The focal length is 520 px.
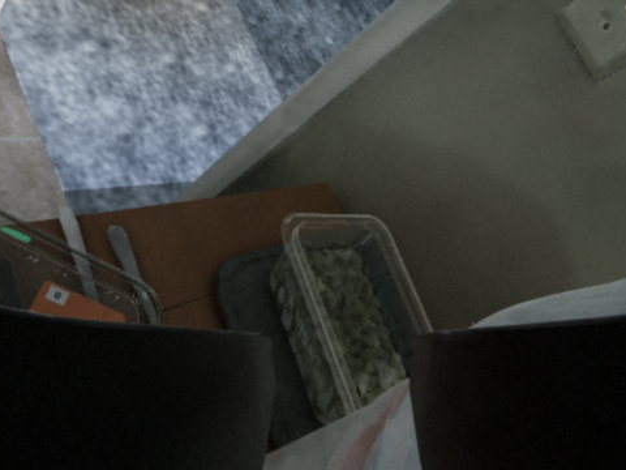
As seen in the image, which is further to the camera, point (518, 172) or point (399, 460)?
point (518, 172)

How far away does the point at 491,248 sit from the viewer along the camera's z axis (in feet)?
1.725

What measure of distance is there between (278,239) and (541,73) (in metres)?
0.289

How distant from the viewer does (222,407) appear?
0.179 ft

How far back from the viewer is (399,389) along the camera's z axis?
0.717 feet

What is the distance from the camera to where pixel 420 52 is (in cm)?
53.8

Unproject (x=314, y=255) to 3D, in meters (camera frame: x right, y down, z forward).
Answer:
(0.002, 0.018, 0.460)

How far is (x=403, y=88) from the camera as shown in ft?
1.824

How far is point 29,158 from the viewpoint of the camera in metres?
1.337

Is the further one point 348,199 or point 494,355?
point 348,199

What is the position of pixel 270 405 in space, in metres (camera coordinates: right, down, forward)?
(-0.007, 0.027, 0.085)

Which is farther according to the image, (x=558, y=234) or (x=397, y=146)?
(x=397, y=146)

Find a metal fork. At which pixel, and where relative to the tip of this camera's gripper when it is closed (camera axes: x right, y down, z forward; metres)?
(74,238), offset (-0.160, -0.019, 0.264)

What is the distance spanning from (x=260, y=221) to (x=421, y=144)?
196 millimetres

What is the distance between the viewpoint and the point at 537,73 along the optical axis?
1.547ft

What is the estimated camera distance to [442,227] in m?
0.555

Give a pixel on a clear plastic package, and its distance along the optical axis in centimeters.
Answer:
(300,302), 41.3 centimeters

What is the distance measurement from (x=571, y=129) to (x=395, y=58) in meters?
0.198

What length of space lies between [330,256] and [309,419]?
0.140m

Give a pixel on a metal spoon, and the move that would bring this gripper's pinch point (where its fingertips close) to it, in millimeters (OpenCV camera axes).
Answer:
(116, 239), offset (-142, -18, 288)
